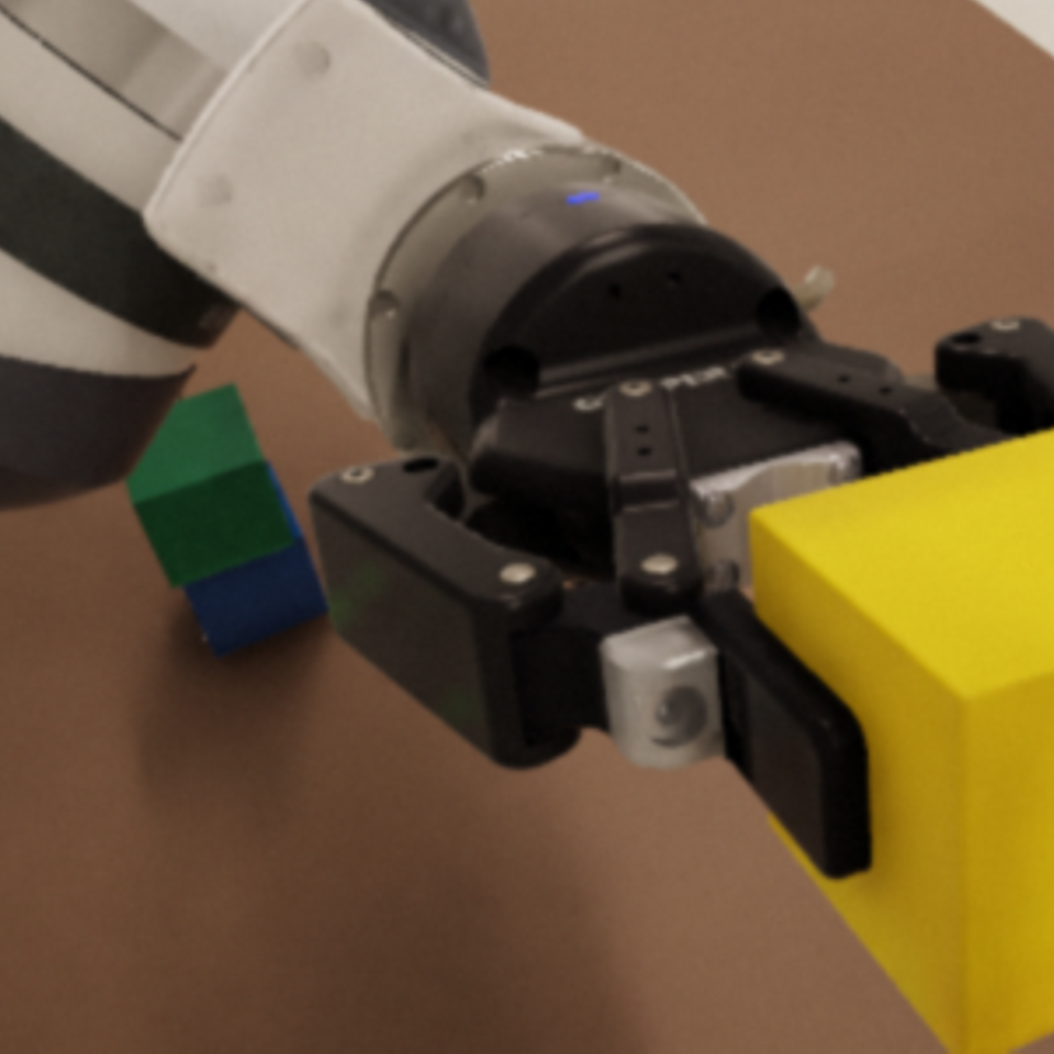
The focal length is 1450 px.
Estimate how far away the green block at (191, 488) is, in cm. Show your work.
Physical size ≈ 4.9 cm
Edge pixels: (133, 510), (265, 462)
Size in the image = sqrt((265 - 133)^2 + (510 - 462)^2) = 140 px
Distance = focal length * physical size / size in the image = 1450 * 4.9 / 140 = 50.8 cm
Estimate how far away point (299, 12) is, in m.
0.289
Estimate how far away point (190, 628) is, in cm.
60.3
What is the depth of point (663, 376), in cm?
26.9
